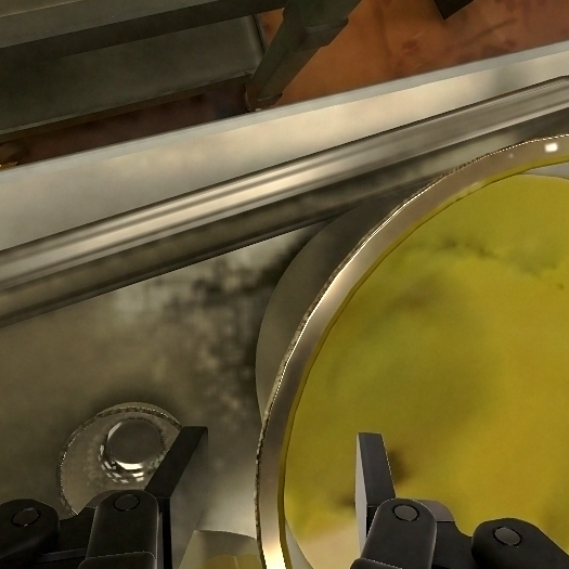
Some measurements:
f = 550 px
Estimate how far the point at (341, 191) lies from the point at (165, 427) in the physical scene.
5 inches

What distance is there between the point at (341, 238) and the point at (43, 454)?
7 inches

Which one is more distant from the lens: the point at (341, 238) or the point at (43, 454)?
The point at (43, 454)

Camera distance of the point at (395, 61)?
43 inches

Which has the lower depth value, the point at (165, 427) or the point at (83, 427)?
The point at (83, 427)

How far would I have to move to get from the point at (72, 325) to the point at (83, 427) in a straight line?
2 inches

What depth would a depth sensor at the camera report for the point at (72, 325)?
10 inches

